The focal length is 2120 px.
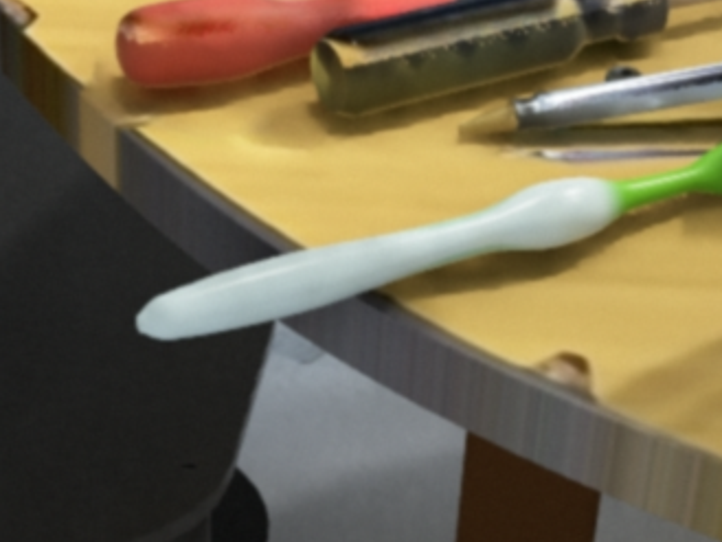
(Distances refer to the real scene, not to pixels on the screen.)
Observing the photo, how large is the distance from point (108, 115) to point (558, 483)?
0.834 ft

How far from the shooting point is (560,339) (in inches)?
16.61

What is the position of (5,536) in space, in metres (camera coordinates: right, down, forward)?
(-0.154, 0.116, 0.919)

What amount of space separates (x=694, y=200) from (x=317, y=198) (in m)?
0.082

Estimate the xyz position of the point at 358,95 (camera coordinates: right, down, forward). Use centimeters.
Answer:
(0.0, -4.0, 47.9)

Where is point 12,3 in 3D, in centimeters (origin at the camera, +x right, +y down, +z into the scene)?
(-8.8, -6.7, 52.9)

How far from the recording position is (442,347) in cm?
41.9

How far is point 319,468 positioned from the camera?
5.351 feet

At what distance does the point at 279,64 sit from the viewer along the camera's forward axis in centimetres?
50.9

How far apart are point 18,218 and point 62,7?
2.003 ft

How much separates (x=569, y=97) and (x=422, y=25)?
3.7cm

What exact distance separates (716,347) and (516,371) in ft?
0.136

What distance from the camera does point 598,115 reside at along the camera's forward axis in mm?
484

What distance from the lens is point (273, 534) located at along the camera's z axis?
1.565 m

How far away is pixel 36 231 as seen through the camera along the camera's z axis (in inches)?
44.03

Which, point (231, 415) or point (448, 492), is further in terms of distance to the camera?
point (448, 492)

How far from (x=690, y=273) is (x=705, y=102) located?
61mm

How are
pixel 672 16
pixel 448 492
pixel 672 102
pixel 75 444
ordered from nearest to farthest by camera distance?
pixel 672 102 → pixel 672 16 → pixel 75 444 → pixel 448 492

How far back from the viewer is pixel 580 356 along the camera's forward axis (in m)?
0.417

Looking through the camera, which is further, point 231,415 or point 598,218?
point 231,415

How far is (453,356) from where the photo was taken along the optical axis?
418 mm

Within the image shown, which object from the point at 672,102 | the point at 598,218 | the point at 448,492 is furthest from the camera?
the point at 448,492
